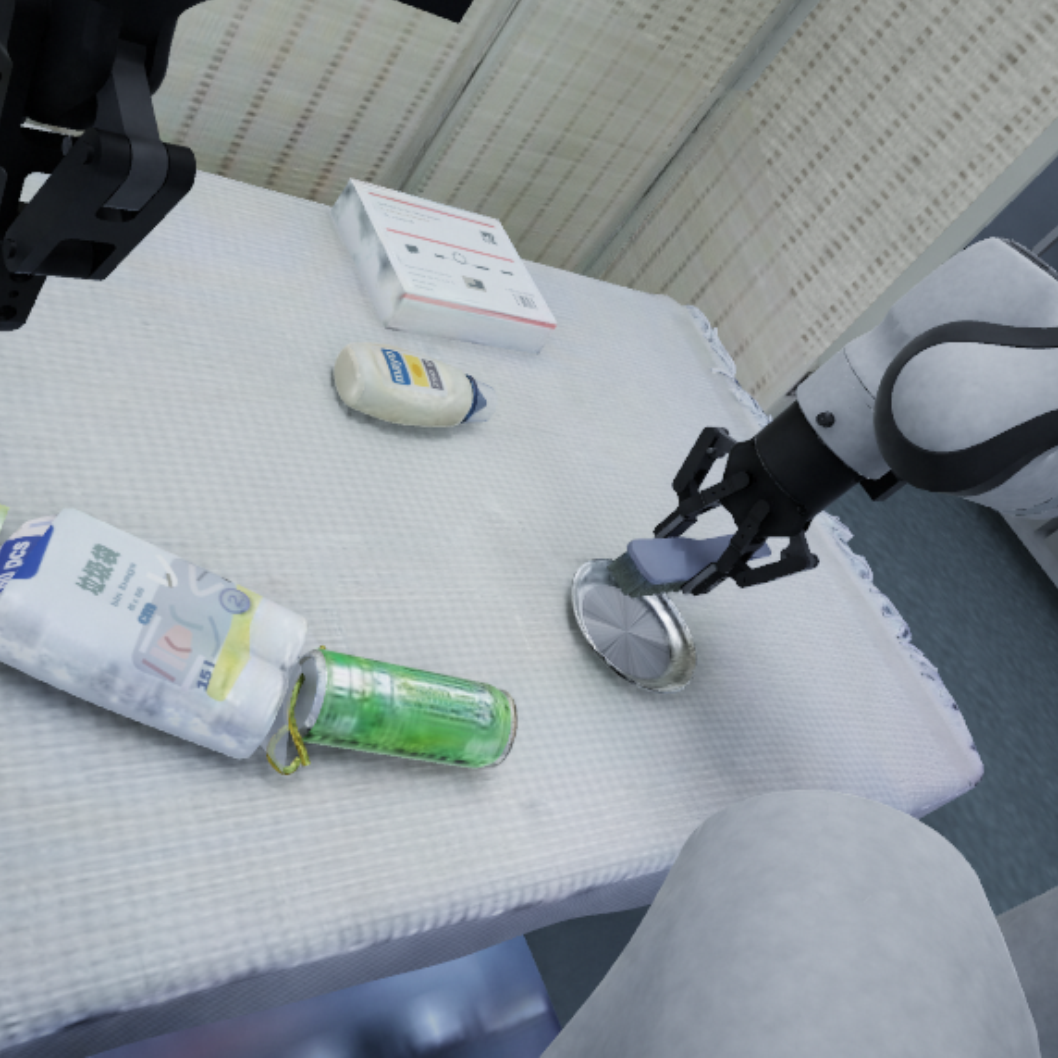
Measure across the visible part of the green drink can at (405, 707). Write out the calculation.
True span ≈ 5.5 cm
Opposite edges: (397, 756), (412, 667)
Span in pixels = √((412 - 397)² + (756 - 667)²) = 90 px
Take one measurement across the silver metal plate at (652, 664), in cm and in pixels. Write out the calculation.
True span ≈ 13.5 cm
Opposite edges: (577, 570), (689, 682)
Span in pixels = √((689 - 577)² + (682 - 570)²) = 158 px
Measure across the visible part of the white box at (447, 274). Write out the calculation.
True span ≈ 21.6 cm
Opposite edges: (347, 247), (545, 302)
Span in pixels = √((545 - 347)² + (302 - 247)²) = 205 px
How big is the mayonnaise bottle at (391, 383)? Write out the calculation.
True span ≈ 12.4 cm
Opposite edges: (335, 365), (469, 409)
Span in pixels = √((469 - 335)² + (409 - 365)²) = 141 px
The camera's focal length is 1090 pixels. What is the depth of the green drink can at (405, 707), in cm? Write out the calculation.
Depth = focal length · true span / span in pixels = 1090 · 5.5 / 90 = 66.6 cm
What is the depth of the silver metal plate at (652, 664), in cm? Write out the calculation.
Depth = focal length · true span / span in pixels = 1090 · 13.5 / 158 = 93.1 cm
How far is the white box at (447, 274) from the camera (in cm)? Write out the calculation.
Depth = focal length · true span / span in pixels = 1090 · 21.6 / 205 = 114.8 cm
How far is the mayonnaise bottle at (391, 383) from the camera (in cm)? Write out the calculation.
Depth = focal length · true span / span in pixels = 1090 · 12.4 / 141 = 95.9 cm
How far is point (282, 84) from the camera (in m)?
1.16
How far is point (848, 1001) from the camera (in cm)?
25.1
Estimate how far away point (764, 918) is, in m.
0.27
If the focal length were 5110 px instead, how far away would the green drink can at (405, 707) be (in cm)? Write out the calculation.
Depth = focal length · true span / span in pixels = 5110 · 5.5 / 90 = 312.3 cm
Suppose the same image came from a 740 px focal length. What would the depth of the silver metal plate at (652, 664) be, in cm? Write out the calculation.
Depth = focal length · true span / span in pixels = 740 · 13.5 / 158 = 63.2 cm
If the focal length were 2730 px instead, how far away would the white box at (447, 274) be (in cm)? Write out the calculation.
Depth = focal length · true span / span in pixels = 2730 · 21.6 / 205 = 287.6 cm
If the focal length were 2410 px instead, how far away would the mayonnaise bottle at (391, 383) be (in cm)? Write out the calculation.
Depth = focal length · true span / span in pixels = 2410 · 12.4 / 141 = 211.9 cm
